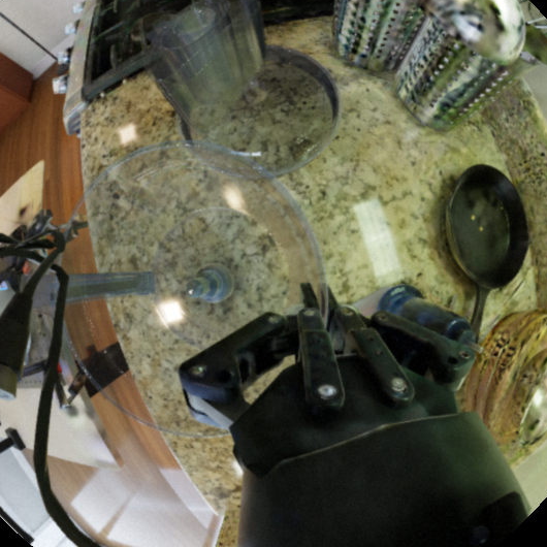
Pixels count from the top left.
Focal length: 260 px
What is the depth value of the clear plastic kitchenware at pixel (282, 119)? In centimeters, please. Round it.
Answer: Around 23 centimeters.
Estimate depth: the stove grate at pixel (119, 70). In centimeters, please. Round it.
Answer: Approximately 26 centimeters.
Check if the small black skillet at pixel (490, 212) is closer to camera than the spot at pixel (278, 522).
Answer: nope
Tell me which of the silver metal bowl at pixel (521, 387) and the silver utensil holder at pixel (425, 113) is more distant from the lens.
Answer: The silver utensil holder.
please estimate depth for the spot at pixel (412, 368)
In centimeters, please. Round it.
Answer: Estimated at 11 centimeters.
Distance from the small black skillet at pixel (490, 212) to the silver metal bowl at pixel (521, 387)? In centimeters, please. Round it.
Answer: Approximately 23 centimeters.
